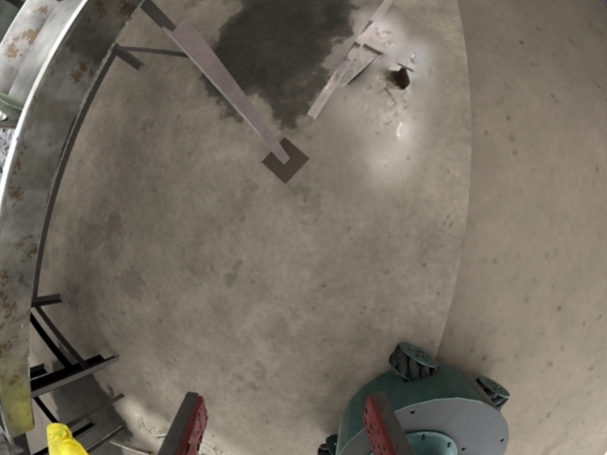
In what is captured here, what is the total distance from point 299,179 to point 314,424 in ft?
2.782

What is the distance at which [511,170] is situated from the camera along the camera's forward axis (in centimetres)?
74.8

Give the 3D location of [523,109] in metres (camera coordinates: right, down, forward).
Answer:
(0.802, -0.406, 0.736)

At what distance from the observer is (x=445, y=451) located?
1.545ft

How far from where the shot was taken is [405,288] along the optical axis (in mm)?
801

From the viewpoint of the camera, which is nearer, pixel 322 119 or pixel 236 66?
pixel 322 119

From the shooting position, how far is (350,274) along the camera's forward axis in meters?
0.830

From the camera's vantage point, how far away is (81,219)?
3.394 feet

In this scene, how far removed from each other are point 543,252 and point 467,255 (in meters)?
0.319

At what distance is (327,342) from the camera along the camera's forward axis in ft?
2.739

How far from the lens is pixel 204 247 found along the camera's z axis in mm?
913

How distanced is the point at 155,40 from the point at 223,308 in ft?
4.103

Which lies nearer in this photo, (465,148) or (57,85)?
(57,85)

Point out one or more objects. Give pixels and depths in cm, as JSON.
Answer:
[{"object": "yellow cover", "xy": [76, 452], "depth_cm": 50.7}]

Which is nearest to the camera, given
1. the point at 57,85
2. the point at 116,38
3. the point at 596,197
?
the point at 57,85

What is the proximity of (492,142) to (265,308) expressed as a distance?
0.926 m

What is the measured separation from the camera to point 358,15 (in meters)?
0.842

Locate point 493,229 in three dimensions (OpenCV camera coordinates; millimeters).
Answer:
(605, 12, 757)
